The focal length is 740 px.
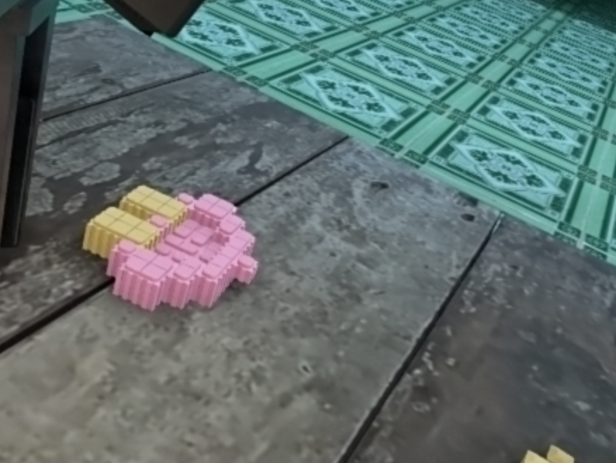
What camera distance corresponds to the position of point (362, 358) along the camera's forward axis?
0.853ft

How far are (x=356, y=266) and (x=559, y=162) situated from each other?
1.177 metres

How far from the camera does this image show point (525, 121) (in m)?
1.540

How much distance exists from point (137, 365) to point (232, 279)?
5.8 centimetres

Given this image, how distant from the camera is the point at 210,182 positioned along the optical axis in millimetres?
331

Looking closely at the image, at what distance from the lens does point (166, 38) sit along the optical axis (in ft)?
4.373

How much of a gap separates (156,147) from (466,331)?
162mm

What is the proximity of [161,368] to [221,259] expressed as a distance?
48 mm

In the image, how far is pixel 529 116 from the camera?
5.193 ft

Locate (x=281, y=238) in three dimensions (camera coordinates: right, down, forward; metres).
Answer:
(-0.011, 0.002, 0.309)

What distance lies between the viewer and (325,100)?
1302 mm

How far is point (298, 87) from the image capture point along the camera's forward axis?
4.320ft

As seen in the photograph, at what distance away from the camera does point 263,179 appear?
13.70 inches

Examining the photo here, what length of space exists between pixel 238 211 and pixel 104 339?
0.332 ft

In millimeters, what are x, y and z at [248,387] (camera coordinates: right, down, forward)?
(-18, 47, 232)

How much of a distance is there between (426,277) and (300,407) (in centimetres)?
10.6

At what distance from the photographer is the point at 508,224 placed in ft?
1.264

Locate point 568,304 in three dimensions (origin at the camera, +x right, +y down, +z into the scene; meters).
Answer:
(0.116, 0.032, 0.333)
